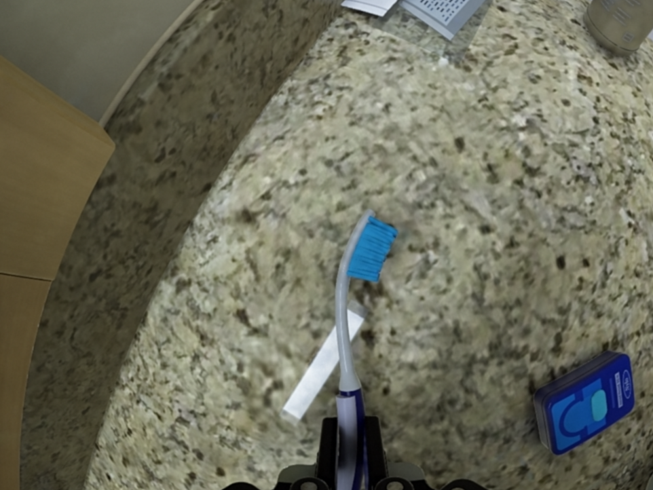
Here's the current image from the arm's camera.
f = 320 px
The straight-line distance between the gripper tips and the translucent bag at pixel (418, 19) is 9.4 in.
